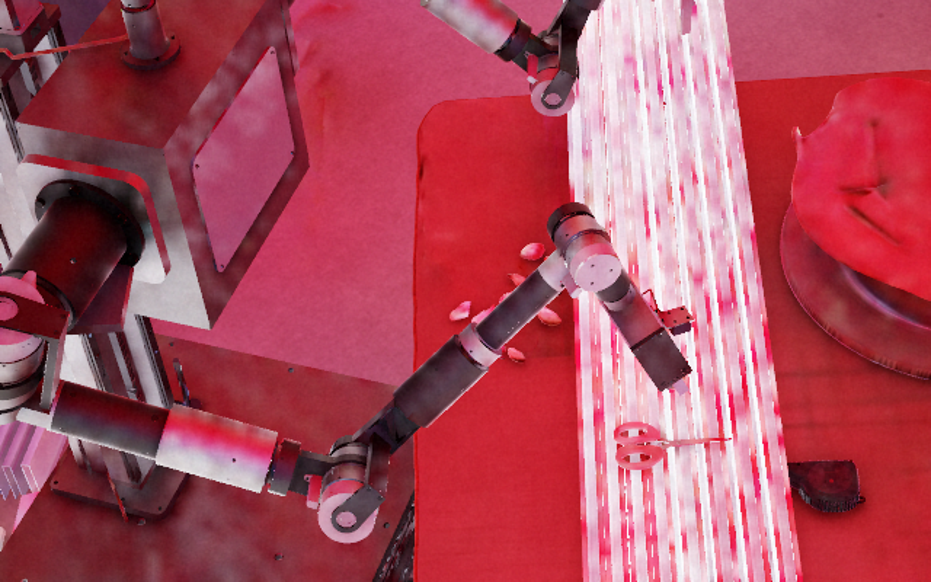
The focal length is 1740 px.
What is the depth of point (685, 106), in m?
2.45
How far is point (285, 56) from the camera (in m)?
2.08
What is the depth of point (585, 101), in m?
2.46
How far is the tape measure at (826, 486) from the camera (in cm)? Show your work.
Real span ~ 6.1 cm
Opposite edges: (826, 459), (826, 511)
Apparent span = 511 - 459 = 52 px
Distance = focal length * real span / apparent span = 1740 * 6.1 / 52 = 204.1 cm
